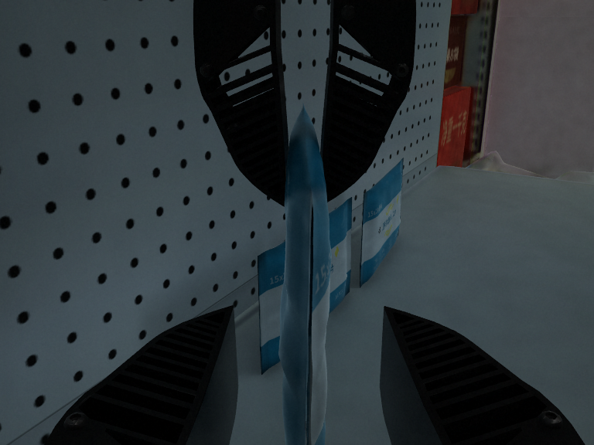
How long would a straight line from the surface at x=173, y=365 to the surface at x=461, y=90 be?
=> roughly 1973 millimetres
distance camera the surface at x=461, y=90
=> It's 1932 millimetres away.
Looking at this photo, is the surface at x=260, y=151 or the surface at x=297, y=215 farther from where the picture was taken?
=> The more distant is the surface at x=260, y=151.
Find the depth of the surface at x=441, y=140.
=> Approximately 1830 millimetres.
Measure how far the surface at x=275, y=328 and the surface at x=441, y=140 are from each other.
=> approx 1579 millimetres
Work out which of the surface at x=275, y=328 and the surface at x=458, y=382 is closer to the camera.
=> I'd say the surface at x=458, y=382.
